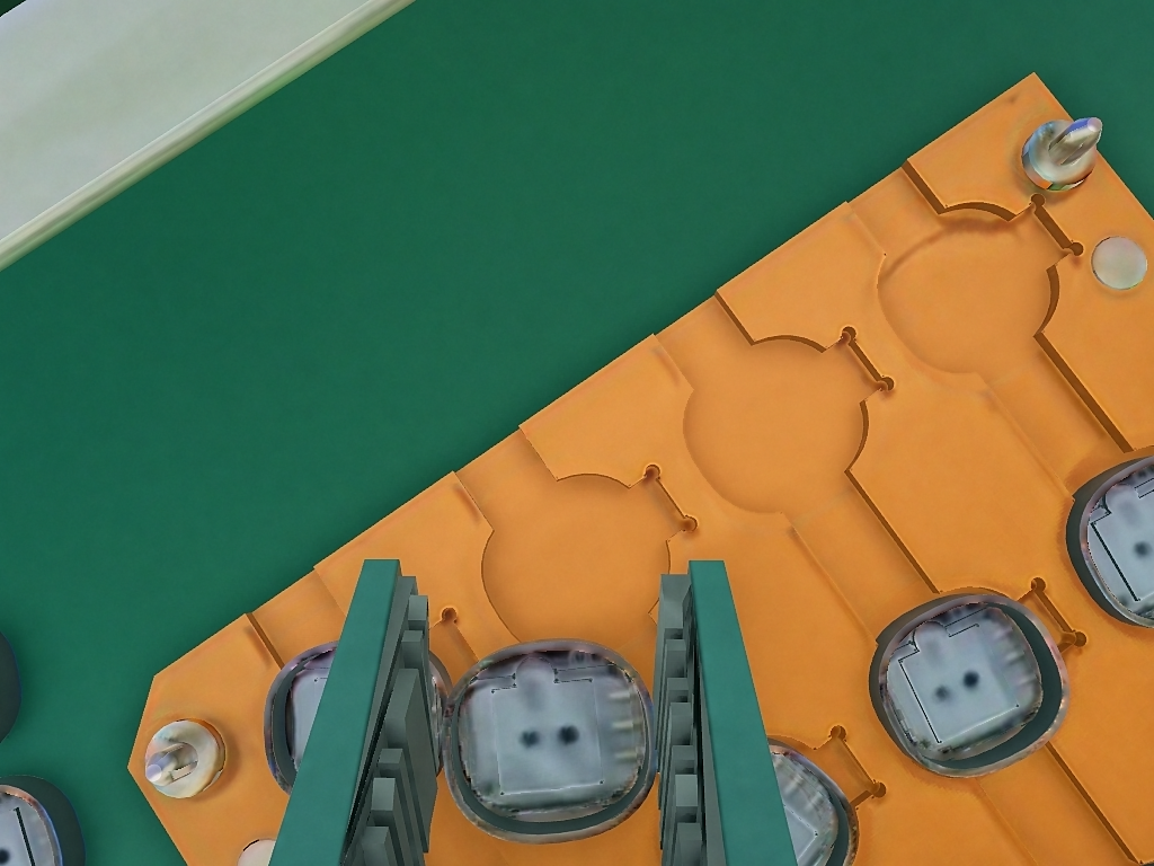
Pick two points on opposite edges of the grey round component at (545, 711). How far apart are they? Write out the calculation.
True size: about 2.6 cm
Opposite edges: (540, 639), (556, 843)
Size in pixels = sqrt((556 - 540)^2 + (843 - 639)^2) = 205 px
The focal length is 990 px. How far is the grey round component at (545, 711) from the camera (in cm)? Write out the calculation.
Distance from the camera = focal length * true size / size in pixels = 990 * 2.6 / 205 = 12.6 cm
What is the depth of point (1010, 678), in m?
0.158
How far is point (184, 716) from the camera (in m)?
0.156
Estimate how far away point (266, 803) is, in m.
0.154
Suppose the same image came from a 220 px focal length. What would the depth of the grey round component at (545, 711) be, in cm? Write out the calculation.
Distance from the camera = focal length * true size / size in pixels = 220 * 2.6 / 205 = 2.8 cm
